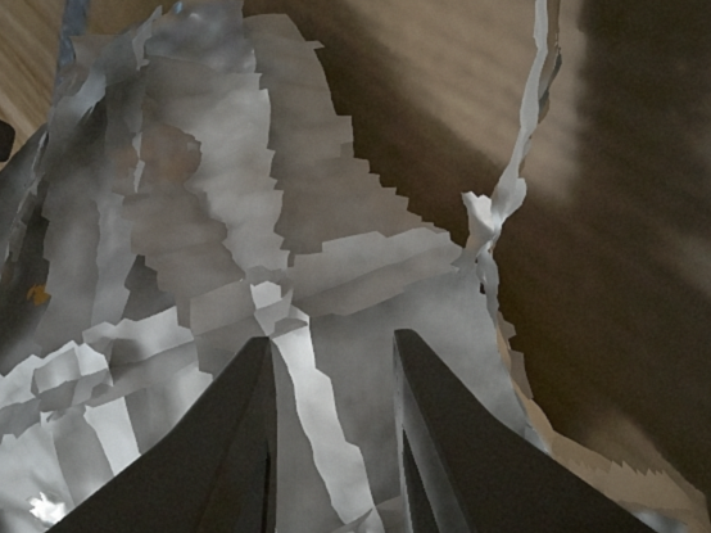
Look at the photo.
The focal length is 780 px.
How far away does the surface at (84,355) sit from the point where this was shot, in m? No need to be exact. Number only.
0.14
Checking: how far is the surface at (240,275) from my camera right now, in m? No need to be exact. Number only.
0.14
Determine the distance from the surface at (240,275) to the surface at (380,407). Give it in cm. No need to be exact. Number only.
3
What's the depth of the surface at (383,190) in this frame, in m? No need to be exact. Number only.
0.16
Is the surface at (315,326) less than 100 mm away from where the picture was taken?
No.
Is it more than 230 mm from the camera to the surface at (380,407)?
No.
